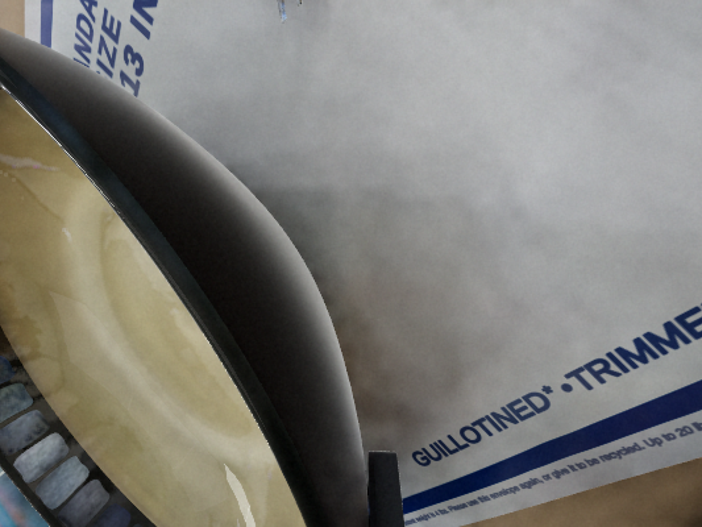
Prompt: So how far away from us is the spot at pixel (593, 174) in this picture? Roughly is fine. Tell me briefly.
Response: About 3in.

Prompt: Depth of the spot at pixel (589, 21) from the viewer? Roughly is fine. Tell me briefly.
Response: Looks like 3in.

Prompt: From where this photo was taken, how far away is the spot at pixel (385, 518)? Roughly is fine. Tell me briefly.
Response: Maybe 3in.

